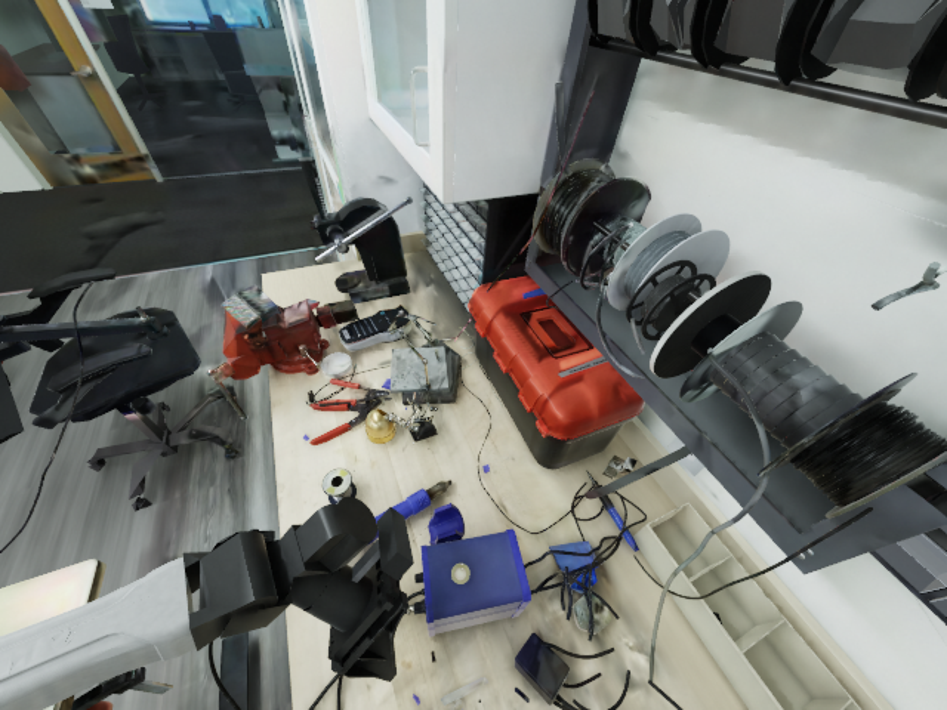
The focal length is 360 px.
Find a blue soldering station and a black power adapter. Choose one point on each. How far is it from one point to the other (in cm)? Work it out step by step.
Blue soldering station: pixel (486, 596), depth ≈ 50.4 cm
Black power adapter: pixel (549, 666), depth ≈ 53.3 cm
Gap in the image plane ≈ 15.5 cm
Depth gap = 53.3 − 50.4 = 2.9 cm
Distance = √(gap in the image plane² + depth gap²) = √(15.5² + 2.9²) = 15.8 cm
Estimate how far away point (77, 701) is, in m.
0.572
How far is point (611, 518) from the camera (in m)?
0.730
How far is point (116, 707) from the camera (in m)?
1.141
